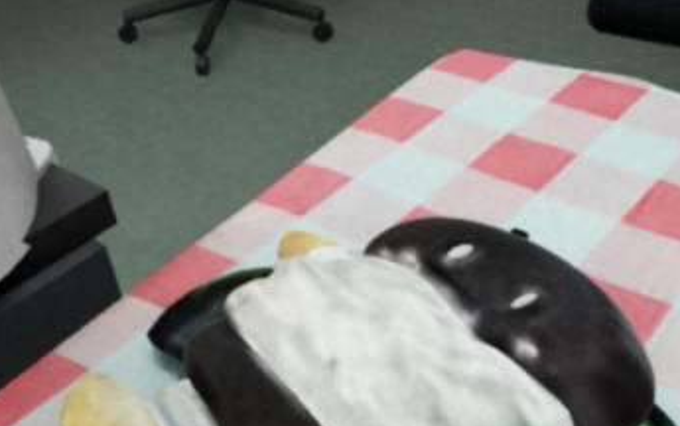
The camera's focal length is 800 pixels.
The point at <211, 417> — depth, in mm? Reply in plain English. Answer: The camera sees the point at <211, 417> at a depth of 242 millimetres.
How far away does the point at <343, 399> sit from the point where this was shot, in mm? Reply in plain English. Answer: By my estimate, the point at <343, 399> is 225 millimetres from the camera.
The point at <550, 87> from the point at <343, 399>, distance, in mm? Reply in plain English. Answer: As the crow flies, the point at <550, 87> to the point at <343, 399> is 300 millimetres.
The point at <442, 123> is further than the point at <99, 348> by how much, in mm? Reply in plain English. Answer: The depth gap between the point at <99, 348> and the farther point at <442, 123> is 127 millimetres.
